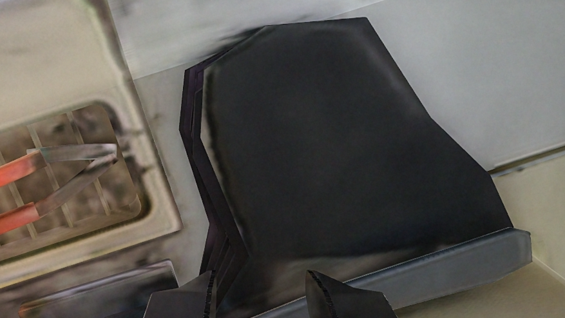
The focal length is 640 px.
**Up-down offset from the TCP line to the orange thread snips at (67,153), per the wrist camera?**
0.022 metres up relative to the gripper axis.

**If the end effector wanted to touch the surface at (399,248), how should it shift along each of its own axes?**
The gripper should go 0.060 metres right, 0.018 metres down and 0.083 metres forward.

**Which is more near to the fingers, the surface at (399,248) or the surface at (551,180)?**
Closest is the surface at (399,248).

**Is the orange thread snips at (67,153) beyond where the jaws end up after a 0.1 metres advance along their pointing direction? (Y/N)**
N

